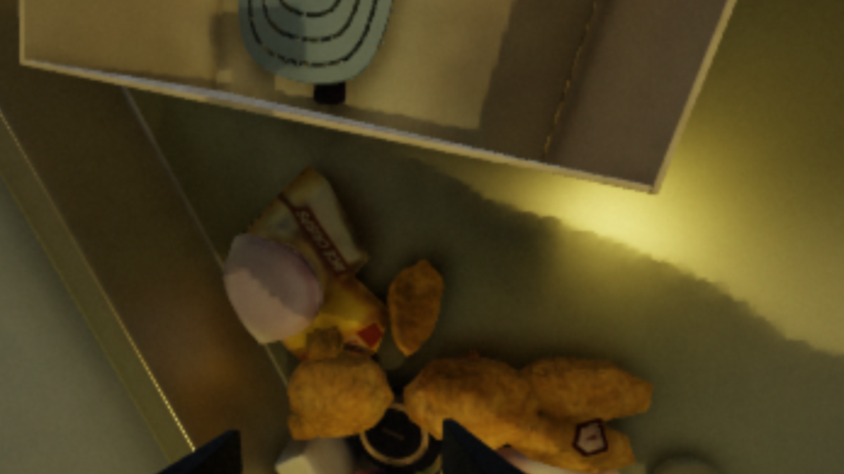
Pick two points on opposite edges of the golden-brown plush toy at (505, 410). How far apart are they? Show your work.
Real size ≈ 13.0 cm
Edges: (403, 403), (613, 418)
Size in pixels = √((613 − 403)² + (418 − 403)²) = 211 px
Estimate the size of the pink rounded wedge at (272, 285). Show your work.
Real size ≈ 7.2 cm
Edges: (246, 233), (296, 333)
Size in pixels = √((296 − 246)² + (333 − 233)²) = 112 px
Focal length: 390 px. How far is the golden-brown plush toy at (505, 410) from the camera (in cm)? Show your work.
Depth = focal length × real size / size in pixels = 390 × 13.0 / 211 = 24.0 cm
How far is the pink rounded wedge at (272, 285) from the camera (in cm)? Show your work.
Depth = focal length × real size / size in pixels = 390 × 7.2 / 112 = 25.1 cm
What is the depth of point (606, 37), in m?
0.18
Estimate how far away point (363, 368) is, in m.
0.25
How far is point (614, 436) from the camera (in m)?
0.25
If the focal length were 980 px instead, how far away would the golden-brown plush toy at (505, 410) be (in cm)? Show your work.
Depth = focal length × real size / size in pixels = 980 × 13.0 / 211 = 60.4 cm
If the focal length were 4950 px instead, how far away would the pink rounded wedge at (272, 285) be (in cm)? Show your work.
Depth = focal length × real size / size in pixels = 4950 × 7.2 / 112 = 318.2 cm
